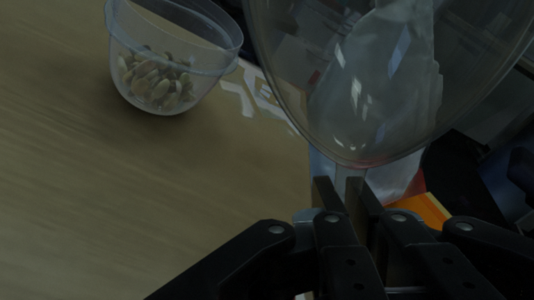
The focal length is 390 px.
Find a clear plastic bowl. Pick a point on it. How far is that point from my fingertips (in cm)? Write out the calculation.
Where the fingertips would meet: pixel (336, 197), depth ~ 16.9 cm
Clear plastic bowl: pixel (147, 61), depth ~ 23.8 cm
Ahead = object depth - fingertip depth = 23.8 - 16.9 = 6.9 cm
Right of the fingertips ~ -10.4 cm
Down from the fingertips ~ -7.5 cm
Total distance = sqrt(ahead**2 + right**2 + down**2) = sqrt(6.9**2 + (-10.4)**2 + (-7.5)**2) = 14.6 cm
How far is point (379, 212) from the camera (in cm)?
13.3
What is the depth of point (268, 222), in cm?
12.1
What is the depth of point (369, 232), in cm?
13.3
